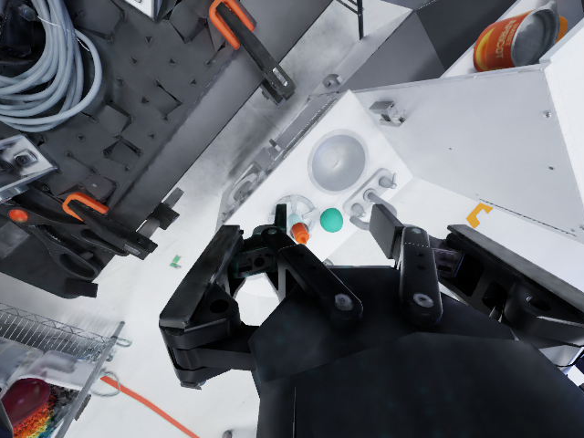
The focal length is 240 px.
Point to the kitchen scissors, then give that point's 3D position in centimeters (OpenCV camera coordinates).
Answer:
(31, 220), at (-31.0, 0.2, 28.0)

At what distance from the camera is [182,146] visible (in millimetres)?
288

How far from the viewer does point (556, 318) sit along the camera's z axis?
7.4 centimetres

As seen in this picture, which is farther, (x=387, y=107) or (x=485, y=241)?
(x=387, y=107)

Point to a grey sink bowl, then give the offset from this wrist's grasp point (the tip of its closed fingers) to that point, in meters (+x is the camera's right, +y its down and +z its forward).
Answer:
(338, 163), offset (0.106, -0.151, 0.495)

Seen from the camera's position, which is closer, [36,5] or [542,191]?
[36,5]

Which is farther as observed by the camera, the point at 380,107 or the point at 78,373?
the point at 78,373

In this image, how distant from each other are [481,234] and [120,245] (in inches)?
13.28

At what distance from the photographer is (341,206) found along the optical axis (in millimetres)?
659

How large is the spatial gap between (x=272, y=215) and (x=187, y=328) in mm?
532

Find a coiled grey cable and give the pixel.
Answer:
[66,72]

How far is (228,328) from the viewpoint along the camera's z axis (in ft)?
0.242

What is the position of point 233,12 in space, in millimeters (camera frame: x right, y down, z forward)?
(-58, -203, 233)

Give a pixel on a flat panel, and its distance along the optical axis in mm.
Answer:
(356, 57), 703 mm

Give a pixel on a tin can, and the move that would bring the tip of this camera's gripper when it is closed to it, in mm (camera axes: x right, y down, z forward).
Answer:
(496, 54), offset (246, -215, 144)

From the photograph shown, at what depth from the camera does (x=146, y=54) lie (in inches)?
9.32

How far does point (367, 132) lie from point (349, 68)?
23.5 centimetres

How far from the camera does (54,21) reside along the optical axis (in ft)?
0.646

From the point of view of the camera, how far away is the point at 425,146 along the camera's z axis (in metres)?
0.474

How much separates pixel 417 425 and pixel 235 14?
12.22 inches

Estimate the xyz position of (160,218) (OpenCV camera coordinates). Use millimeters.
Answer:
(-205, -1, 366)

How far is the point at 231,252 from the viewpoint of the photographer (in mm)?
105
